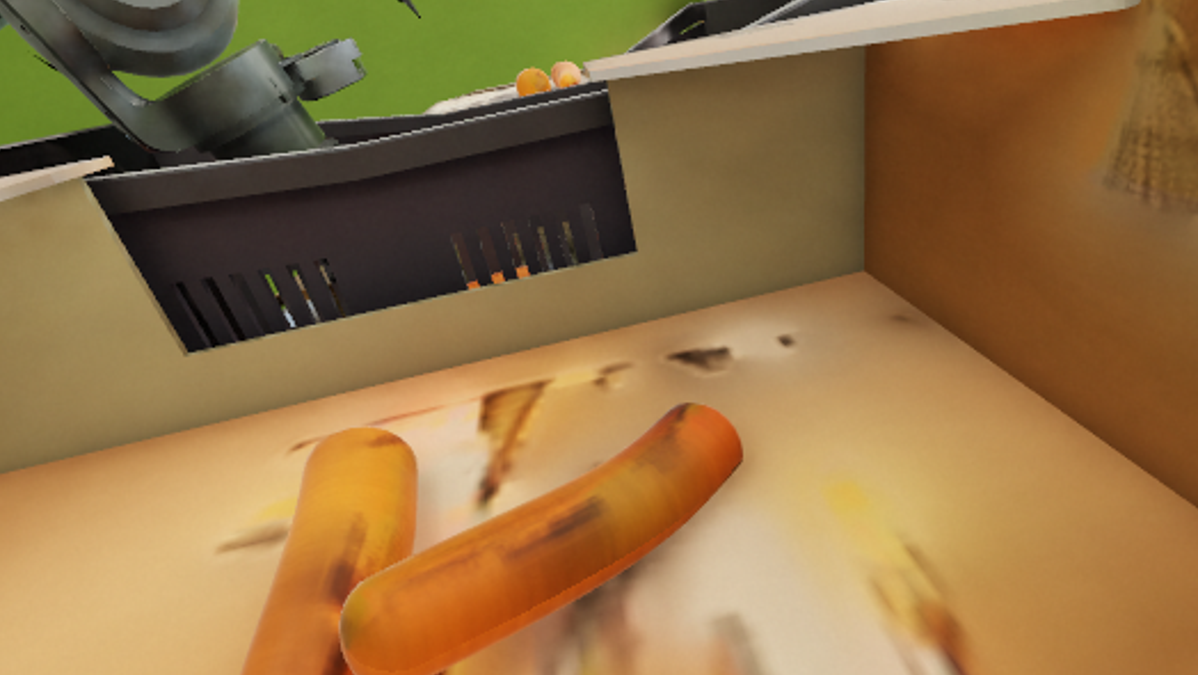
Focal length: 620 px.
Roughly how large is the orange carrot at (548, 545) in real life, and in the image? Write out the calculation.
True size ≈ 13.0 cm
Edges: (345, 659), (740, 438)
Size in the image = √((740 - 345)² + (659 - 438)²) = 453 px
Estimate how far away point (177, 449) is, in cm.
29.6
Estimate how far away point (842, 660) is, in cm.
14.9
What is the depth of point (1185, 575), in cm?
15.3
